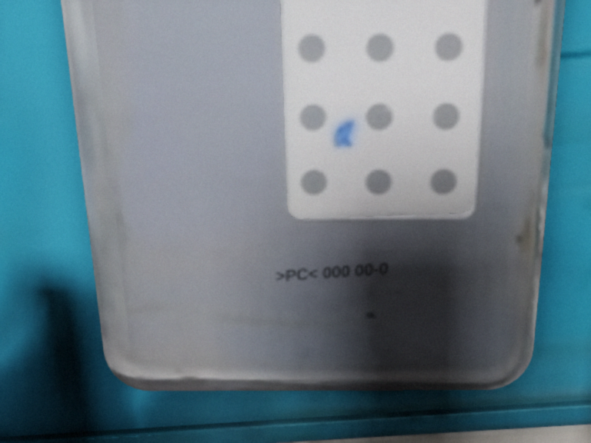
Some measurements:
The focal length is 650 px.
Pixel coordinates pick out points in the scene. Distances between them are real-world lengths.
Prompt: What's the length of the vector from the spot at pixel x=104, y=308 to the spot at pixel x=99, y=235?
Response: 1.3 centimeters

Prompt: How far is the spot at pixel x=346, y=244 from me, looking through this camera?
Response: 10.4 centimeters

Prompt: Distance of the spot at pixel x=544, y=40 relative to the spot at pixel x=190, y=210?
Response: 5.9 centimeters

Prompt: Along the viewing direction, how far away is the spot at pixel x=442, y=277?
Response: 10.5 centimeters

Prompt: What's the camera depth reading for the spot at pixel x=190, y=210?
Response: 10.3 centimeters

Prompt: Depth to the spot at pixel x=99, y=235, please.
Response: 10.4 centimeters

